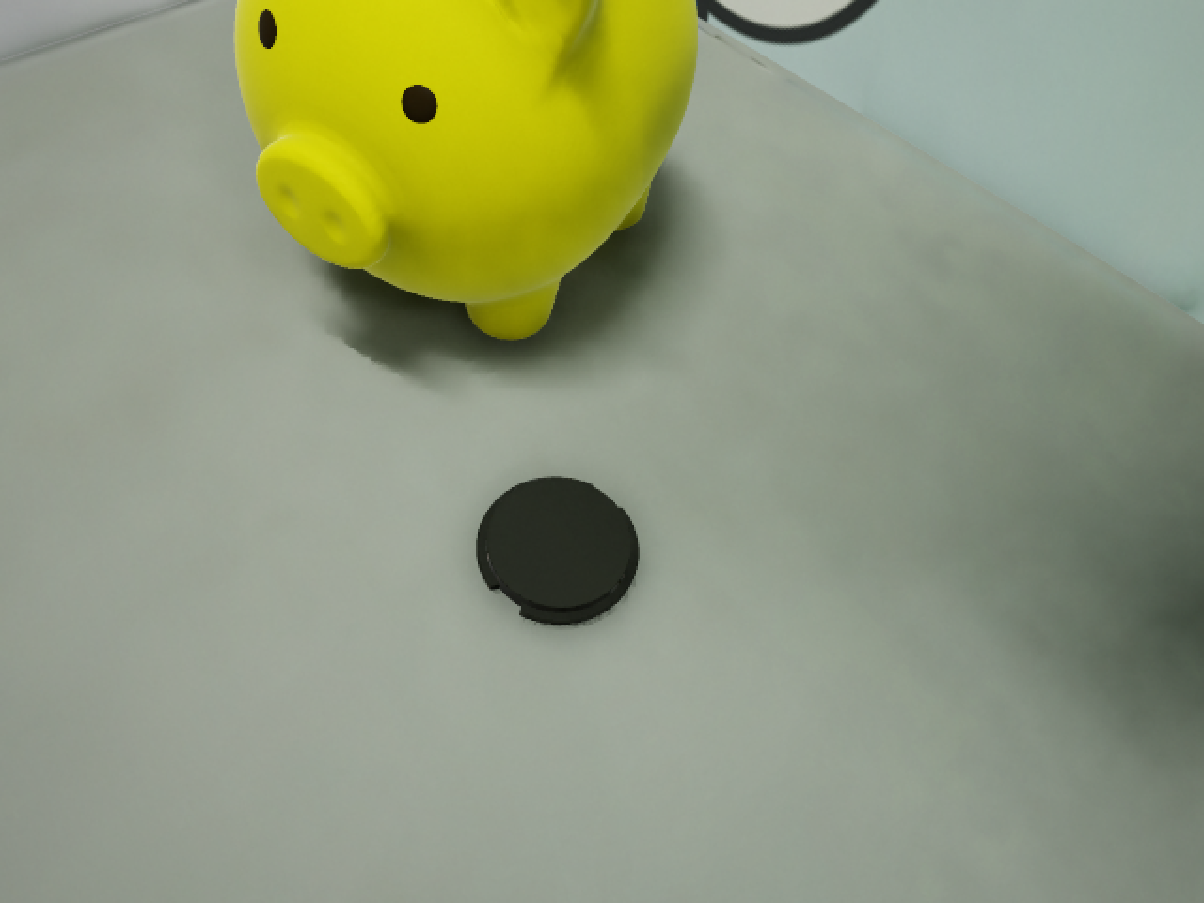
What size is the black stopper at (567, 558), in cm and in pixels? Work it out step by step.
Physical size ≈ 3.3 cm
Opposite edges: (496, 500), (618, 600)
Size in pixels = √((618 - 496)² + (600 - 500)²) = 158 px
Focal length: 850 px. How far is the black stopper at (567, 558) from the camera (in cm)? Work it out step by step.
Depth = focal length · physical size / size in pixels = 850 · 3.3 / 158 = 17.8 cm
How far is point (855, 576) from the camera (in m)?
0.188
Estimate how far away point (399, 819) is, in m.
0.150
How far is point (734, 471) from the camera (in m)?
0.199
